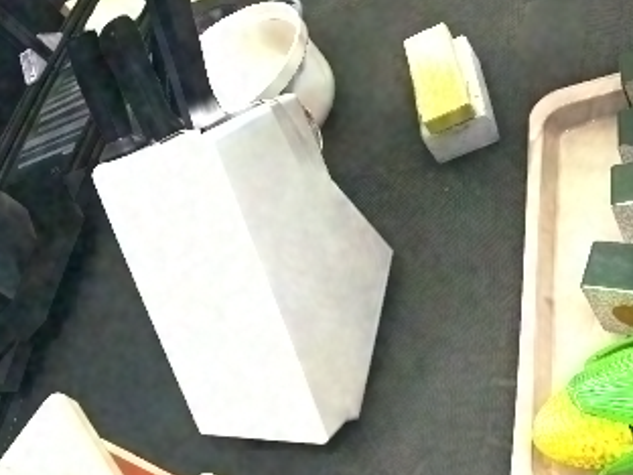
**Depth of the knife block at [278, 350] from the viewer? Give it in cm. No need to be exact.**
Looks like 29 cm.

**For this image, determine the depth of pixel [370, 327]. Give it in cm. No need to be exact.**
Estimated at 34 cm.

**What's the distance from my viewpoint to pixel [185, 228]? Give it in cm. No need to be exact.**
Close to 29 cm.

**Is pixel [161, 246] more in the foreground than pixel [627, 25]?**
yes

